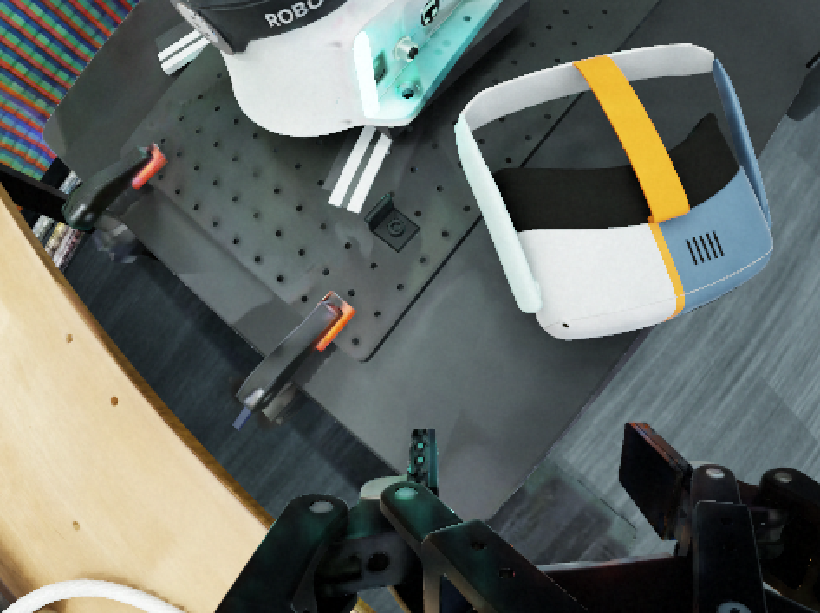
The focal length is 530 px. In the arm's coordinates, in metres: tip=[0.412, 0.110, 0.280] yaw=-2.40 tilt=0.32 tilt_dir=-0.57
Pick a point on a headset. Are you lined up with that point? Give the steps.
Headset: at (602, 279)
Spot straight below the gripper: (493, 411)
Gap right in the picture: about 0.060 m
Gap up in the picture: about 0.077 m
Picture right, in the arm's axes = (cos(yaw), sin(yaw)) = (cos(-2.40), sin(-2.40)) = (-0.737, -0.675)
Picture up, in the arm's axes = (-sin(yaw), cos(yaw)) = (0.675, -0.737)
Move = gap right * picture right + gap up * picture up = 0.060 * (-0.737, -0.675) + 0.077 * (0.675, -0.737) = (0.008, -0.097) m
Target = tip + move = (0.412, 0.110) + (0.008, -0.097) = (0.420, 0.013) m
Distance to move = sqrt(0.008^2 + (-0.097)^2) = 0.097 m
Lined up (within 0.02 m)? 0.097 >= 0.02, so no
